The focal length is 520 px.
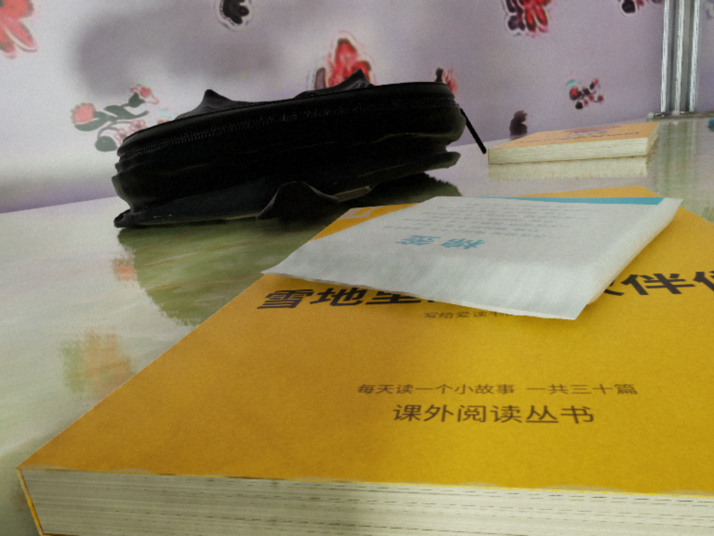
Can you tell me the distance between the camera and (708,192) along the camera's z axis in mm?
268

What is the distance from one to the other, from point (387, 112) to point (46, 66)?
1.731 ft

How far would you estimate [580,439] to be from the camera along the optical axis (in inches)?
2.69

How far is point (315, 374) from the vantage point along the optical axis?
3.82 inches

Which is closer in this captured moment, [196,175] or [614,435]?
[614,435]

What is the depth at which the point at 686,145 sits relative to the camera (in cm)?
47.1

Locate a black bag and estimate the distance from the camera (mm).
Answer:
(232, 177), 321 mm

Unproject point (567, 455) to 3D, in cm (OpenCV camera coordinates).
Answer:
(2.7, 2.4, 6.6)

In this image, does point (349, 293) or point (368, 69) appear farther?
point (368, 69)

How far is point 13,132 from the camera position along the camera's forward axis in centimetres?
64.2

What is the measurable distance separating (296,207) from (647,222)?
0.634ft

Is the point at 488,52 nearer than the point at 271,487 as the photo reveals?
No

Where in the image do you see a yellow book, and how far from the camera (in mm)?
[580,148], 462 mm

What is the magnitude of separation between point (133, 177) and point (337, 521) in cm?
31.2

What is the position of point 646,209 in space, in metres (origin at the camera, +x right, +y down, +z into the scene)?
(0.087, -0.018, 0.152)

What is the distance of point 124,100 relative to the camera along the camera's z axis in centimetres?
66.8

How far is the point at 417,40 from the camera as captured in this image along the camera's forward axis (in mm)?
759

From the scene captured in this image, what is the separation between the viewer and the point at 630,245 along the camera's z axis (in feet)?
0.420

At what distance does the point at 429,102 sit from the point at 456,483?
311 millimetres
